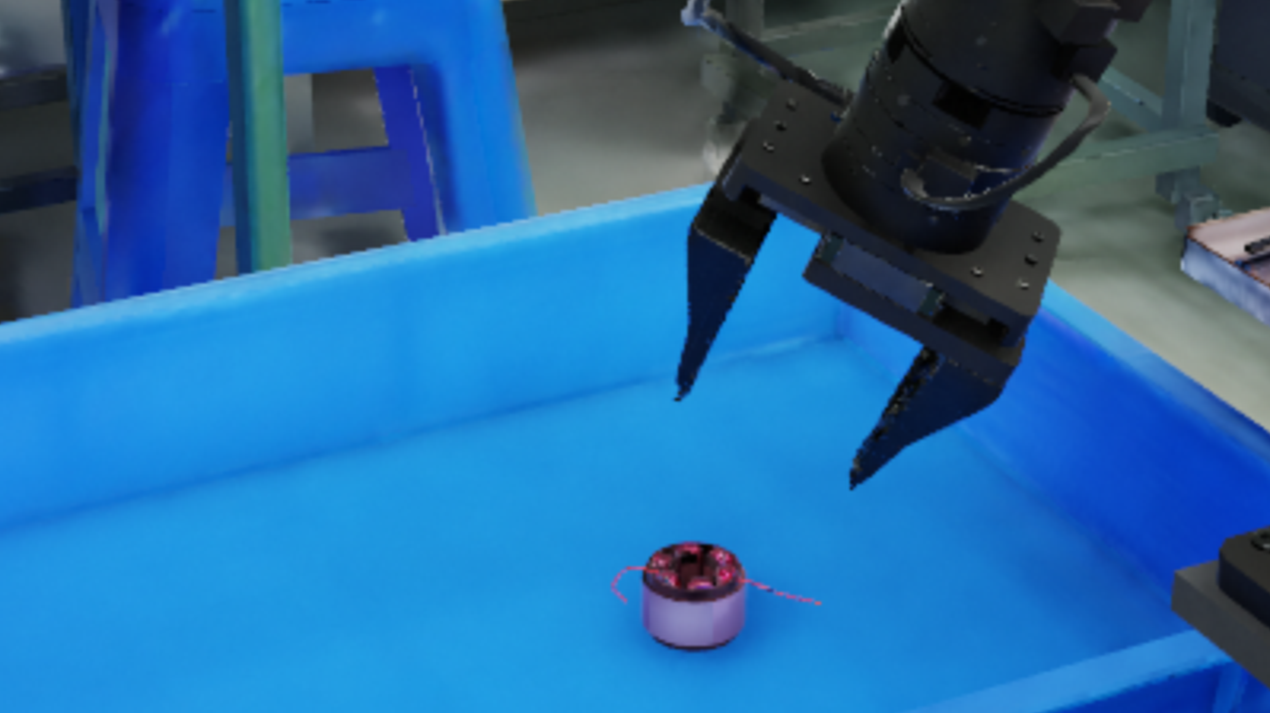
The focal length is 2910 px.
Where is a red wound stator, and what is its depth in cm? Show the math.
Position in the image: (711, 580)
Edges: (650, 557), (736, 636)
Size in pixels = √((736 - 650)² + (636 - 557)²) = 117 px
True size ≈ 4.0 cm
Distance from the camera = focal length × true size / size in pixels = 2910 × 4.0 / 117 = 99.5 cm
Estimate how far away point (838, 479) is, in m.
1.10
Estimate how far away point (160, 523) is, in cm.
106.9
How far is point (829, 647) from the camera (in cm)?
99.1
